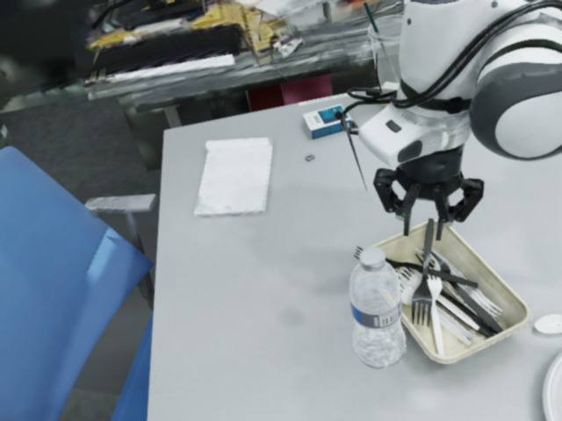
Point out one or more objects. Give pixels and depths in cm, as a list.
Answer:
- black fork (419, 294): 82.9 cm
- white plastic utensil (471, 323): 79.4 cm
- clear water bottle (373, 290): 67.7 cm
- white fork (435, 291): 83.3 cm
- white rectangular sheet (231, 193): 108.9 cm
- black utensil (465, 296): 82.6 cm

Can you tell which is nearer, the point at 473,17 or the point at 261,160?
the point at 473,17

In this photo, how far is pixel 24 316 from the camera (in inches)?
40.95

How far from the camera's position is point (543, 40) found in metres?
0.533

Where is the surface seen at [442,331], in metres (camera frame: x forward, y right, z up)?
(0.809, 0.222, -0.166)

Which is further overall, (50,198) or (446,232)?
(50,198)

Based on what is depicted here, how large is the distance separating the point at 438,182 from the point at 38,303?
0.751 m

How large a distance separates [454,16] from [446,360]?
1.344 ft

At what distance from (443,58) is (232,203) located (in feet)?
1.841

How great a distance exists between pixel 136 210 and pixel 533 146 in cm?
85.3

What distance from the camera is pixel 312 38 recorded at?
146.7cm

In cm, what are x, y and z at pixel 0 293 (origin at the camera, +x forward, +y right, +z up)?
(100.8, -48.2, -14.2)

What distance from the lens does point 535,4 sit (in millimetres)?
558

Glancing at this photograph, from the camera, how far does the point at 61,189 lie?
3.760ft

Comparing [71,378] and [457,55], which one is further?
[71,378]

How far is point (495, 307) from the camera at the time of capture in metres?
0.802

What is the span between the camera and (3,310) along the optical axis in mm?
1006

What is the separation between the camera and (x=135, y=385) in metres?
1.163
